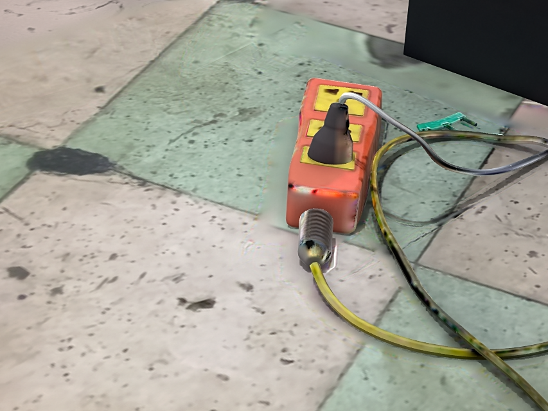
Operator: Compute the depth of the spot at <66, 143> in camera coordinates. Measure in metres. Digits only.
Robot: 1.28
Operator: Pick the farther one: the green pronged bar at <457, 119> or the yellow extension cord at <424, 297>.
Robot: green pronged bar
Operator: What's the distance from my viewpoint to the spot at <475, 333>? Measure in metres. Digits only.
Robot: 1.12
Operator: How much distance separates the camera from the spot at <279, 255>? Measure in metres. Digits only.
Robot: 1.18
Operator: how far the green pronged bar at <457, 119> from the yellow extension cord at <424, 297>
Measure in metres. Digits only.
Robot: 0.25
Operator: Tell me the distance between the camera and the spot at <16, 202>. Measure in metres. Digits only.
Robot: 1.22
